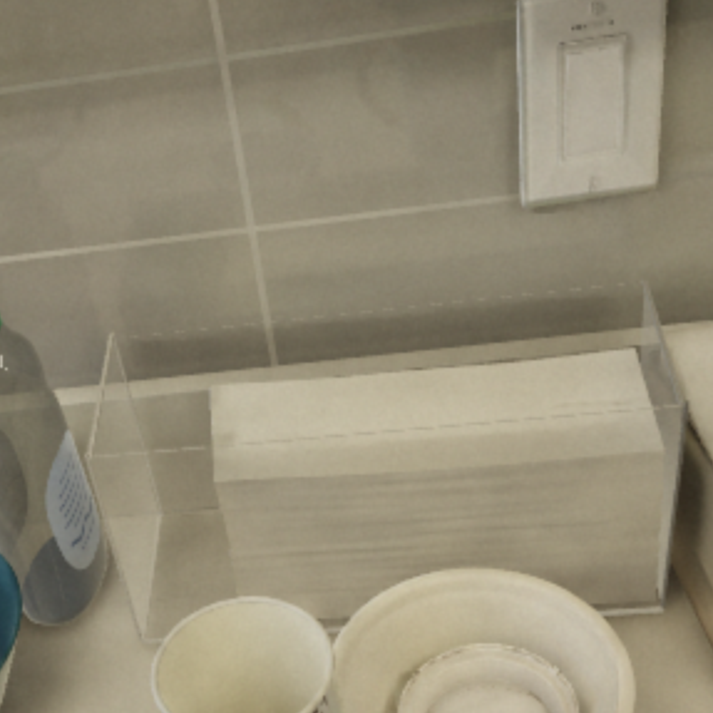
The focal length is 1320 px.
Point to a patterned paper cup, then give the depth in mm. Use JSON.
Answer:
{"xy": [254, 691], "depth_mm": 689}

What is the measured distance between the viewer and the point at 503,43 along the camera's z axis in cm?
70.3

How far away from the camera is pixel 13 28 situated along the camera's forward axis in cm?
68.4

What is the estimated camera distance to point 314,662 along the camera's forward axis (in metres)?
0.656

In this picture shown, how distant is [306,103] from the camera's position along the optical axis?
0.717 meters

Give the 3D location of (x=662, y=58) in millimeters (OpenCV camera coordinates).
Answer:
(150, -147, 707)

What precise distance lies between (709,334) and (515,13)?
21.3cm

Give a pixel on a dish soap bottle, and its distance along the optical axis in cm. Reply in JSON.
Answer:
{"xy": [26, 508], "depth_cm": 73.8}

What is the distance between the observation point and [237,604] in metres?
0.657

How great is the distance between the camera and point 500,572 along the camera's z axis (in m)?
0.736

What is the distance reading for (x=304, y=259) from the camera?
0.777 meters

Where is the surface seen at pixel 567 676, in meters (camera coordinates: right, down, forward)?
(0.114, 0.174, 0.722)

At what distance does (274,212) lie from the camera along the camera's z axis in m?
0.757
